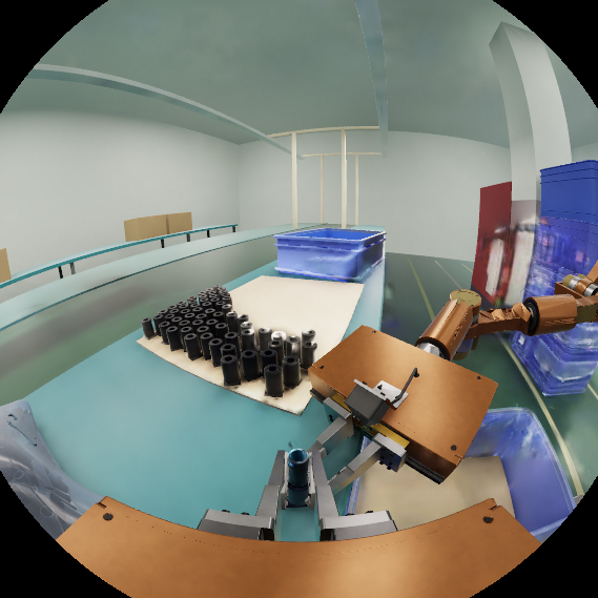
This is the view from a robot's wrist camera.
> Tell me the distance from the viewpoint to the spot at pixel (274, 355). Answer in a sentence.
From the lens, the spot at pixel (274, 355) is about 27.0 cm away.
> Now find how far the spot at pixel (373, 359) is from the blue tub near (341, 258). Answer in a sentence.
The spot at pixel (373, 359) lies at a distance from the blue tub near (341, 258) of about 47.2 cm.
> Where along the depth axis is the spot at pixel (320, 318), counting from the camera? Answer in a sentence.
The z-distance from the camera to the spot at pixel (320, 318) is 43.7 cm.
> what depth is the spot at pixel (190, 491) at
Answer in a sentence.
Along the camera's viewing axis, the spot at pixel (190, 491) is 13.8 cm out.
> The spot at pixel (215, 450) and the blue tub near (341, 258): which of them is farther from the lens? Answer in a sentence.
In terms of distance to the camera, between the spot at pixel (215, 450) and the blue tub near (341, 258) the larger belongs to the blue tub near (341, 258).
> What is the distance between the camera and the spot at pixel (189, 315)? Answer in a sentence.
The spot at pixel (189, 315) lies at roughly 37.8 cm from the camera.
